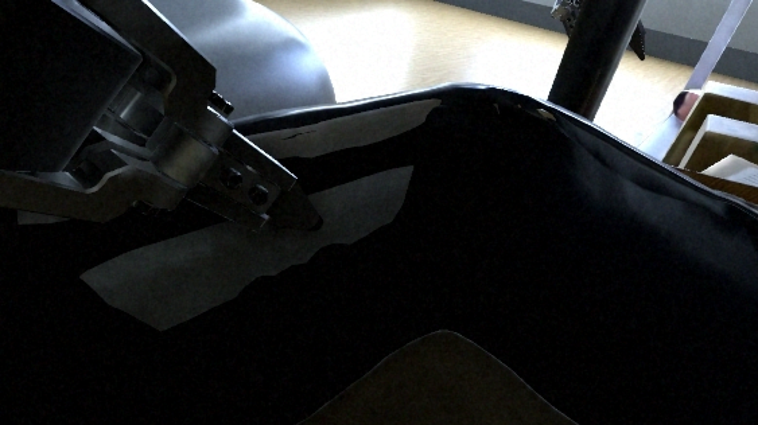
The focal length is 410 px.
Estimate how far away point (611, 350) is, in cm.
19.8
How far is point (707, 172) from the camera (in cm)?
39.6
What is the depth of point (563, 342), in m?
0.215
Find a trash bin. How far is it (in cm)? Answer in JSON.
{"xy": [170, 268], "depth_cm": 12.6}
